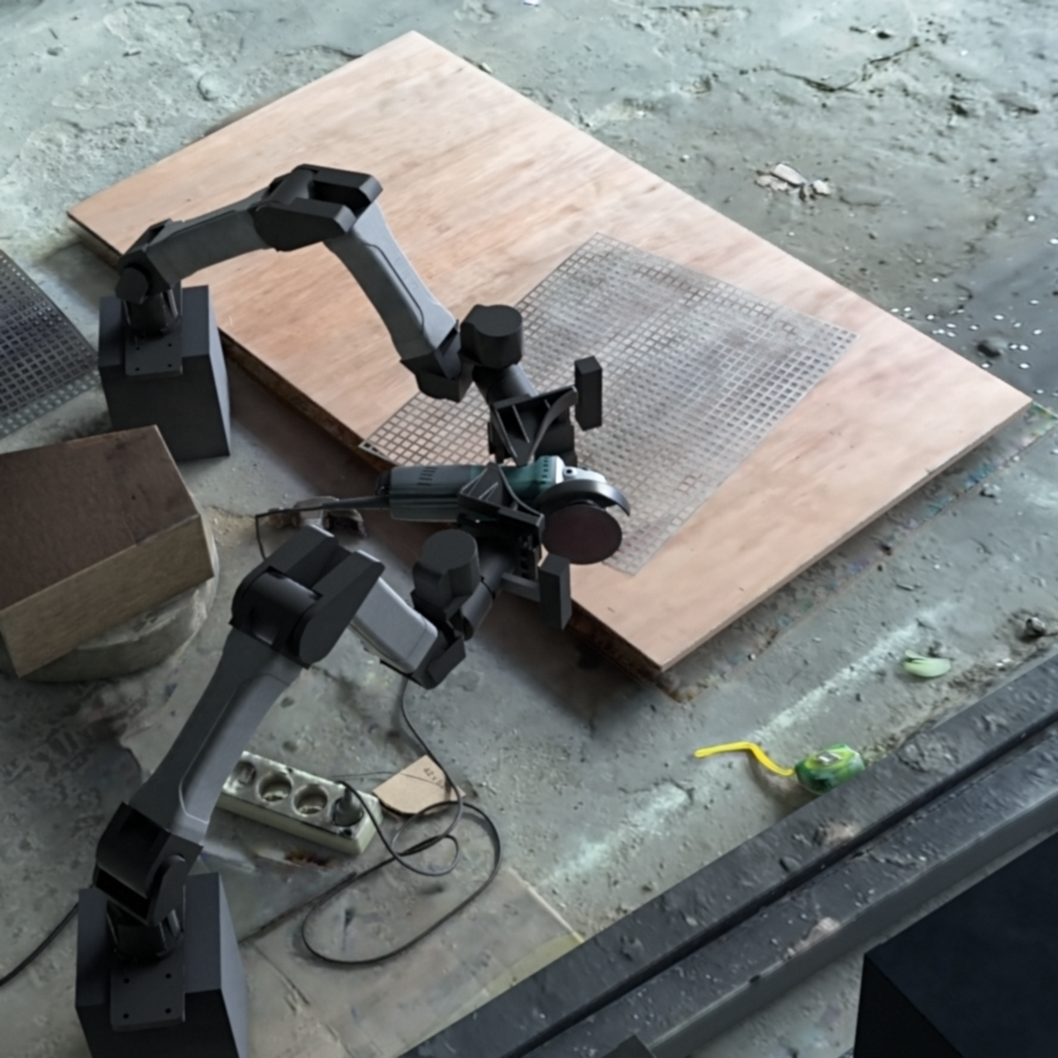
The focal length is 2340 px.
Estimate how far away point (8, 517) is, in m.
2.748
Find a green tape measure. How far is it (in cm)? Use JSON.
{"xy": [820, 765], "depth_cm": 255.6}
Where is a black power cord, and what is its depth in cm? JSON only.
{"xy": [436, 838], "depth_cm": 254.0}
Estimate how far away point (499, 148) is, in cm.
340.0
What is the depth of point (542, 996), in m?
2.313
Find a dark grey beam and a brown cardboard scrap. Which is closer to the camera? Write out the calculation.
Dark grey beam: pixel (779, 939), depth: about 235.2 cm
Brown cardboard scrap: pixel (393, 790), depth: about 262.1 cm
Depths: 235.2 < 262.1
Closer to the camera: dark grey beam
